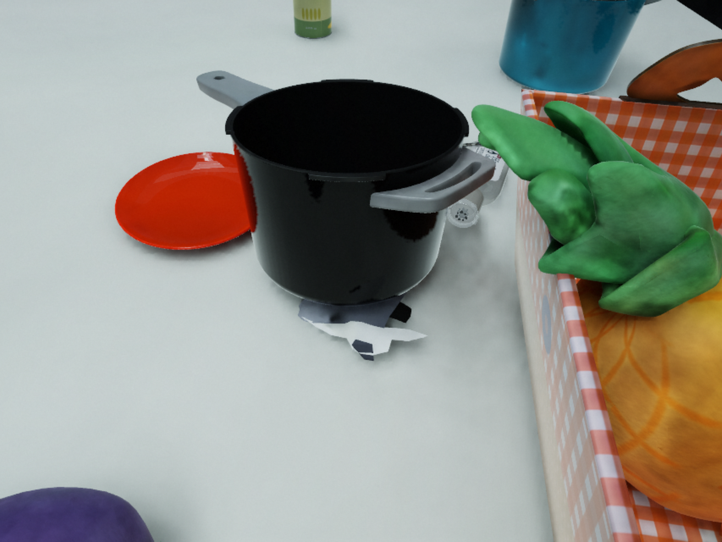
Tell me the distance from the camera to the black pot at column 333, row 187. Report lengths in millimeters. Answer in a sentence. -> The z-distance from the camera to the black pot at column 333, row 187 is 188 millimeters.
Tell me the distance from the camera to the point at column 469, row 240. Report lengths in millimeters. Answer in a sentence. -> The z-distance from the camera to the point at column 469, row 240 is 297 millimeters.
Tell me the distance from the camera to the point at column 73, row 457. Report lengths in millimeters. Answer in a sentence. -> The z-distance from the camera to the point at column 73, row 457 is 195 millimeters.
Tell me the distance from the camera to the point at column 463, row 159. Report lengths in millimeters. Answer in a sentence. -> The z-distance from the camera to the point at column 463, row 159 is 214 millimeters.
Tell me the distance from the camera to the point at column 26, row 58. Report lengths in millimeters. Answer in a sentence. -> The z-distance from the camera to the point at column 26, row 58 is 459 millimeters.
